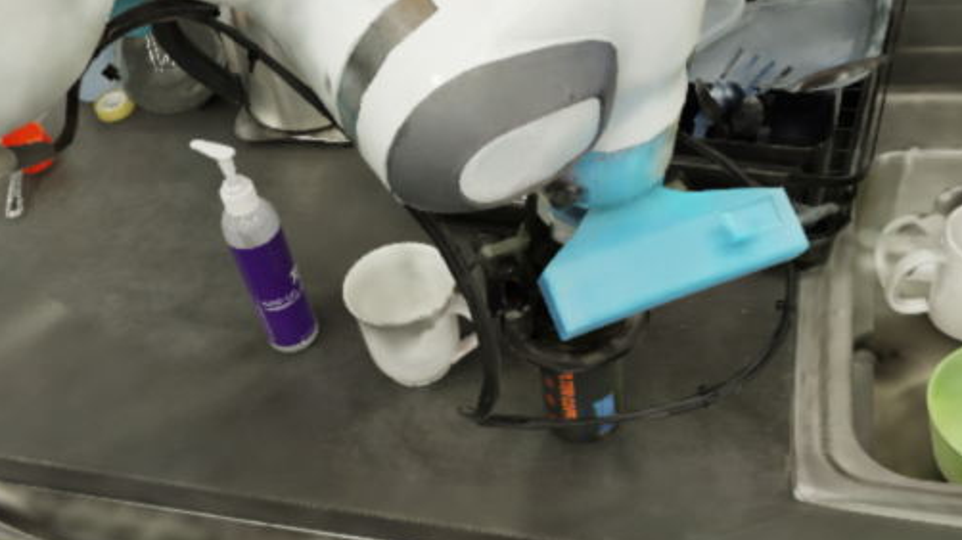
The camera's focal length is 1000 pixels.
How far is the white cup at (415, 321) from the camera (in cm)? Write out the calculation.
Physical size ≈ 11.7 cm
Endpoints: (379, 249), (442, 375)
Size in the image = √((442 - 379)² + (375 - 249)²) = 141 px
Distance = focal length × physical size / size in the image = 1000 × 11.7 / 141 = 83.0 cm
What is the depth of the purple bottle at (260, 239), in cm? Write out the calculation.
Physical size ≈ 4.6 cm
Endpoints: (230, 251), (283, 231)
Size in the image = √((283 - 230)² + (251 - 231)²) = 57 px
Distance = focal length × physical size / size in the image = 1000 × 4.6 / 57 = 80.7 cm
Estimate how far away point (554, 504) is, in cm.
75.4
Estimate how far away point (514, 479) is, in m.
0.774
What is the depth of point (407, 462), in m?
0.804
